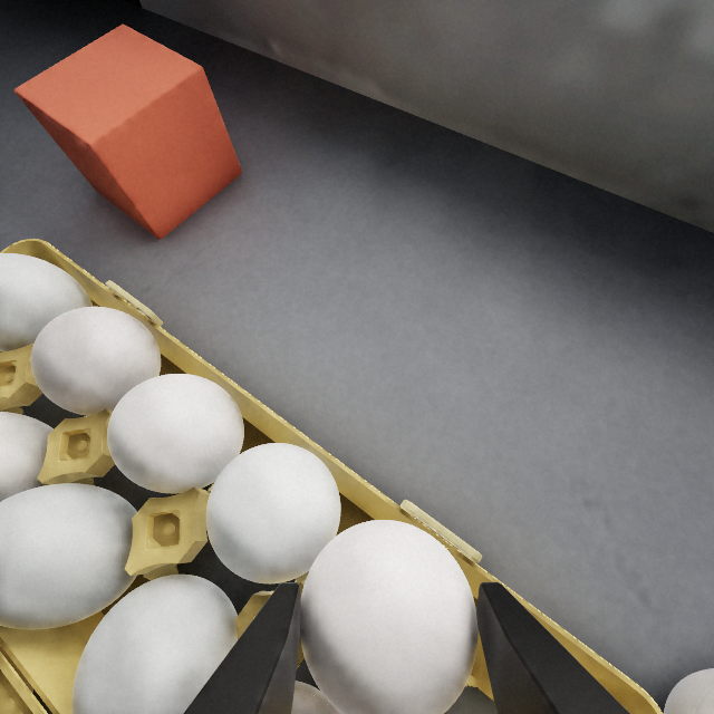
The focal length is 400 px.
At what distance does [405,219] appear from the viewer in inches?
8.16

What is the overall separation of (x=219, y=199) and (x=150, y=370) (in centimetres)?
11.9

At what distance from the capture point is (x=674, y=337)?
172 mm

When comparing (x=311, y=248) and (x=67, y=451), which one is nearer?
(x=67, y=451)

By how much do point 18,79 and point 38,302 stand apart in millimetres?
244

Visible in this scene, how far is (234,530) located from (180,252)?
0.15 meters

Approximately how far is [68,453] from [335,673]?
0.11m

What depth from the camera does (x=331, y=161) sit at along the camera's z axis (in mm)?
227

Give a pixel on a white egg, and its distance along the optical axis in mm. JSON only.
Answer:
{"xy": [389, 659], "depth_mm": 69}

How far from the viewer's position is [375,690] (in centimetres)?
7.0

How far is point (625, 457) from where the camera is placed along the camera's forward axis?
153mm

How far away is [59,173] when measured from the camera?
23.6cm

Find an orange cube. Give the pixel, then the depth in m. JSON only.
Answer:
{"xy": [162, 143], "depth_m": 0.182}

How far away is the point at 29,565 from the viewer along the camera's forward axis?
0.10 metres

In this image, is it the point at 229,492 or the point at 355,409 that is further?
the point at 355,409

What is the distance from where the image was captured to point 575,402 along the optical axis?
0.536 feet

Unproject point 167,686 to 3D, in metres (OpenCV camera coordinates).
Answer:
(-0.041, 0.072, 0.089)

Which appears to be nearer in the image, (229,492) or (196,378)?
(229,492)

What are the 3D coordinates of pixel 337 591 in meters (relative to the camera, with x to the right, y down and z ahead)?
(-0.004, 0.044, 0.075)
